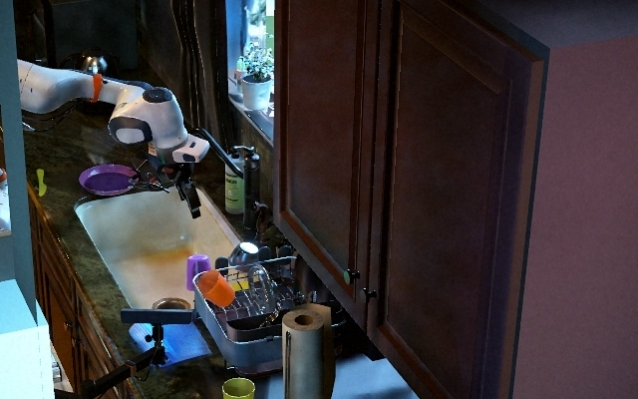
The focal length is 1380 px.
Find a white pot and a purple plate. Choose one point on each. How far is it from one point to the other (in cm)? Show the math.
White pot: pixel (262, 86), depth ≈ 411.2 cm
Purple plate: pixel (118, 177), depth ≈ 433.7 cm
Offset across the image ≈ 53.5 cm
Depth offset = 433.7 − 411.2 = 22.5 cm
Distance = √(offset across the image² + depth offset²) = √(53.5² + 22.5²) = 58.0 cm
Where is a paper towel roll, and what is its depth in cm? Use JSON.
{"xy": [318, 327], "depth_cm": 311.0}
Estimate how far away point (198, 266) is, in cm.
363.0
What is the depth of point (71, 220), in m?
4.09
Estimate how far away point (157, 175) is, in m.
3.28
